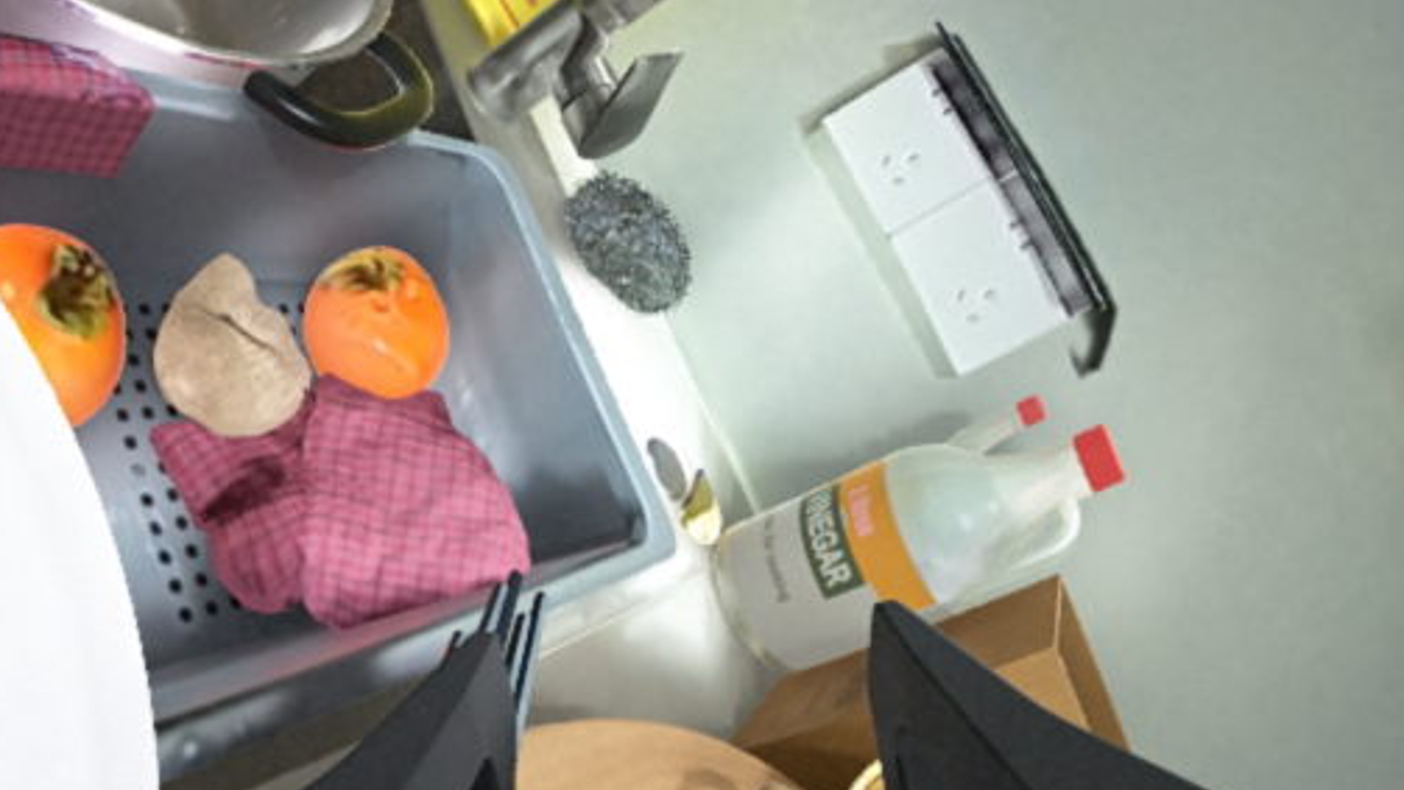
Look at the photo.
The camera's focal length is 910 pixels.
So how long's the grey steel wool scrubber?
(A) 9.2 centimetres
(B) 5.9 centimetres
-> A
Is the orange persimmon at pixel x=350, y=328 more than 10 centimetres wide, edge to edge?
(A) No
(B) Yes
-> A
Tell me which of the vinegar bottle at pixel x=861, y=548 and the grey steel wool scrubber sits nearer to the lens.
(A) the vinegar bottle
(B) the grey steel wool scrubber
-> A
